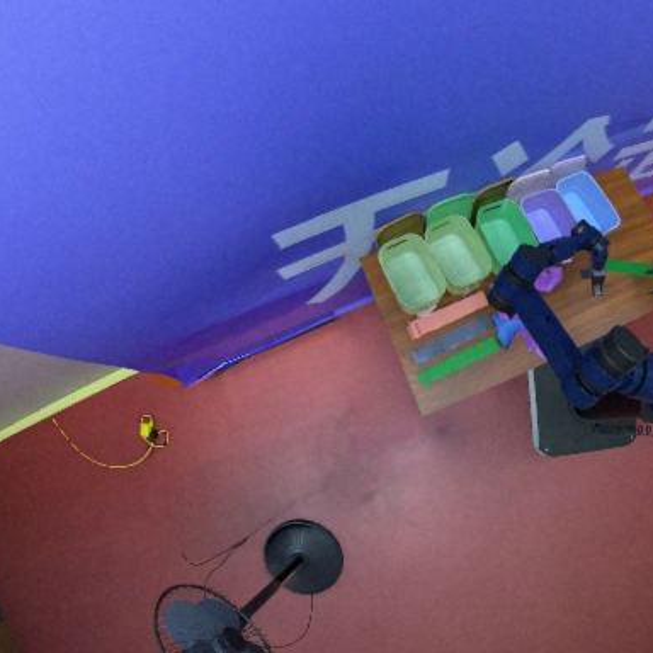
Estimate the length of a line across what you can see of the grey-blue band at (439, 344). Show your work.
Physical span ≈ 29.4 cm
Edge pixels: (413, 358), (489, 320)
Apparent span = √((489 - 413)² + (358 - 320)²) = 85 px
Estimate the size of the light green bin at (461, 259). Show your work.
Physical span ≈ 25.6 cm
Edge pixels: (441, 219), (475, 287)
Apparent span = √((475 - 441)² + (287 - 219)²) = 76 px
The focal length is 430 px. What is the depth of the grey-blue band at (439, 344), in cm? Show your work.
Depth = focal length × physical span / apparent span = 430 × 29.4 / 85 = 148.7 cm
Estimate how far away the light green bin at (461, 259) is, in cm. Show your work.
Depth = focal length × physical span / apparent span = 430 × 25.6 / 76 = 144.8 cm
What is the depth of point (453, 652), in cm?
185.2
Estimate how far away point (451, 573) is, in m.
1.95
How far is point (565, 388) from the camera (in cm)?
80.0
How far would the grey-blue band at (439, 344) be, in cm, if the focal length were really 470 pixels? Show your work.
Depth = focal length × physical span / apparent span = 470 × 29.4 / 85 = 162.6 cm
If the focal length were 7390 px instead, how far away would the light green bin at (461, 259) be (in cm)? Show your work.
Depth = focal length × physical span / apparent span = 7390 × 25.6 / 76 = 2489.3 cm
